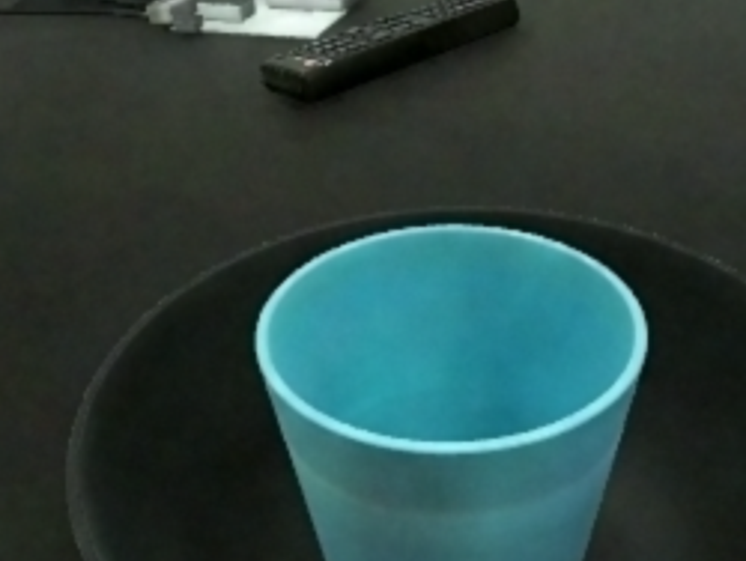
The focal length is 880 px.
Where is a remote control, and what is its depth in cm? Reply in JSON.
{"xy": [487, 10], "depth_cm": 62.0}
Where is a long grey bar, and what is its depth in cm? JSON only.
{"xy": [186, 4], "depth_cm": 68.7}
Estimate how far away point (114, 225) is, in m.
0.413
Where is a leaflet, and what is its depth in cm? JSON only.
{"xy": [270, 22], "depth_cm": 67.6}
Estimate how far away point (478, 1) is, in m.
0.624
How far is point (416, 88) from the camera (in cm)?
54.7
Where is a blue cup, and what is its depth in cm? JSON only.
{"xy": [401, 413], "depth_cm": 23.0}
